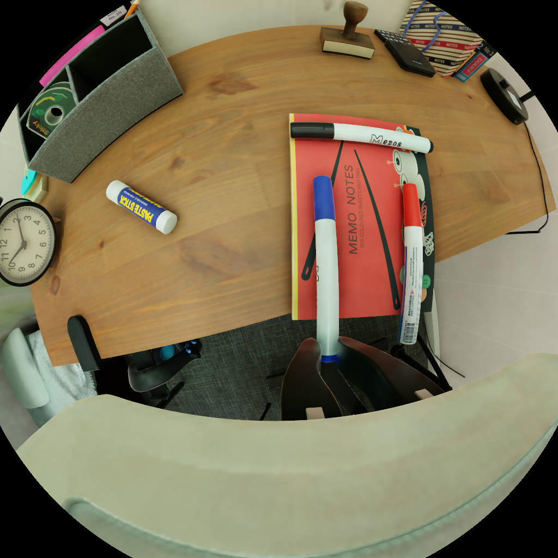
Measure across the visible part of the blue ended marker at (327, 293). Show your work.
Real size ≈ 9.5 cm
Edges: (326, 219), (328, 362)
Apparent size = √((328 - 326)² + (362 - 219)²) = 143 px
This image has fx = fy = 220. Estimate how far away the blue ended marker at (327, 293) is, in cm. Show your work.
Depth = focal length · real size / apparent size = 220 · 9.5 / 143 = 14.6 cm
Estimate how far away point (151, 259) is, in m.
0.171
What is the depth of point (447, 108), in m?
0.157
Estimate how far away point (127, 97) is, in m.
0.119
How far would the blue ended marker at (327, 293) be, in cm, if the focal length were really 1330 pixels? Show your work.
Depth = focal length · real size / apparent size = 1330 · 9.5 / 143 = 88.4 cm
